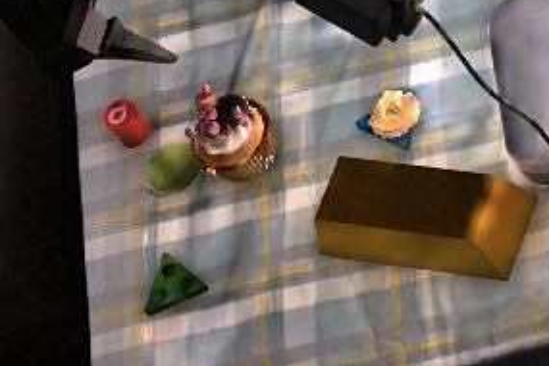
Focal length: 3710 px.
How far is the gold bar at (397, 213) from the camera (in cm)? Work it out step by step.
Real span ≈ 16.0 cm
Edge pixels: (320, 203), (525, 231)
Apparent span = sqrt((525 - 320)^2 + (231 - 203)^2) = 207 px
Distance = focal length * real span / apparent span = 3710 * 16.0 / 207 = 286.8 cm
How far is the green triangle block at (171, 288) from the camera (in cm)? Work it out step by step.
Real span ≈ 4.5 cm
Edge pixels: (150, 315), (187, 269)
Apparent span = sqrt((187 - 150)^2 + (315 - 269)^2) = 59 px
Distance = focal length * real span / apparent span = 3710 * 4.5 / 59 = 283.0 cm
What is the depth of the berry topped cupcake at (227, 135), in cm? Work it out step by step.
Real span ≈ 6.7 cm
Edge pixels: (196, 125), (275, 151)
Apparent span = sqrt((275 - 196)^2 + (151 - 125)^2) = 83 px
Distance = focal length * real span / apparent span = 3710 * 6.7 / 83 = 299.5 cm
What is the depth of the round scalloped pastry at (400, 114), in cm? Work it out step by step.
Real span ≈ 3.9 cm
Edge pixels: (369, 114), (418, 114)
Apparent span = 418 - 369 = 49 px
Distance = focal length * real span / apparent span = 3710 * 3.9 / 49 = 295.3 cm
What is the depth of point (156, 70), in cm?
300.3
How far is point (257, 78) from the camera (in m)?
2.953
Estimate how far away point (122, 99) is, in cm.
300.1
